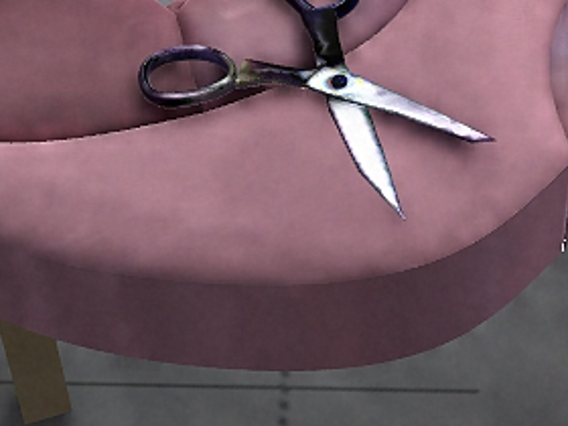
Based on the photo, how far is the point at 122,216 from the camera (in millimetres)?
811

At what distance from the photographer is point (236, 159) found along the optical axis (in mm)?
829

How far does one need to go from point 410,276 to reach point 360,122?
0.090m

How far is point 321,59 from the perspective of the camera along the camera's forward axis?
0.862 m

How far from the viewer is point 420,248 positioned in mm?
795

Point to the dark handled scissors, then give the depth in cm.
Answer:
[329,53], 86.3 cm

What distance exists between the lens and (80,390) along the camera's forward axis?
2020 mm

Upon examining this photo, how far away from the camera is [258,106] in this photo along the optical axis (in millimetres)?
855

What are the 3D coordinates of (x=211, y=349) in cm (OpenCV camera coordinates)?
(-3.7, 7.0, 83.6)

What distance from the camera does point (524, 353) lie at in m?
2.033

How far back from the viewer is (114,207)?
815mm

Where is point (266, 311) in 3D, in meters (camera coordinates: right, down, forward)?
(-0.009, 0.049, 0.808)

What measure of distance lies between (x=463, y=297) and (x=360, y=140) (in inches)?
3.73
